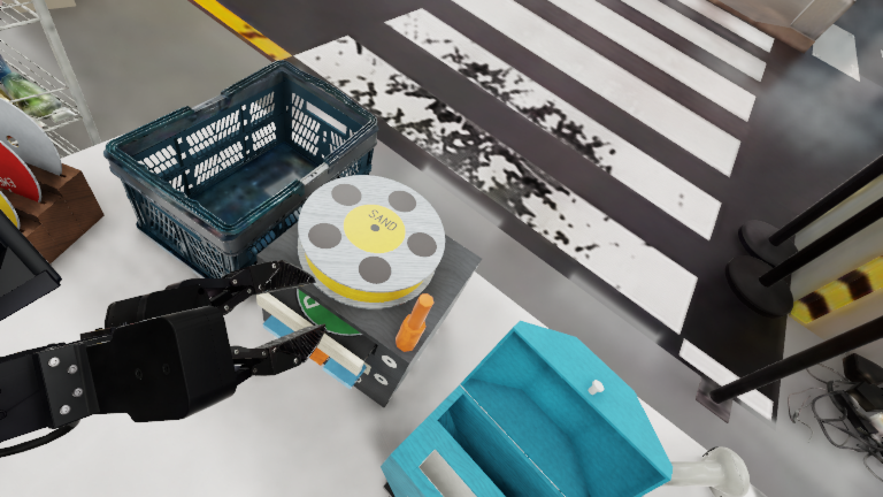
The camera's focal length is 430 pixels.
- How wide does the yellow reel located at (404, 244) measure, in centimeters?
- 16.7 centimetres.
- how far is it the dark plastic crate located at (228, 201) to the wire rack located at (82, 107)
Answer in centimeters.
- 77.3 centimetres.
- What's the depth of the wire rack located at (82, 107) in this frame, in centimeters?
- 111.9 centimetres.
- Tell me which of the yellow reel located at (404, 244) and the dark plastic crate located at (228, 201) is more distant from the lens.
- The dark plastic crate.
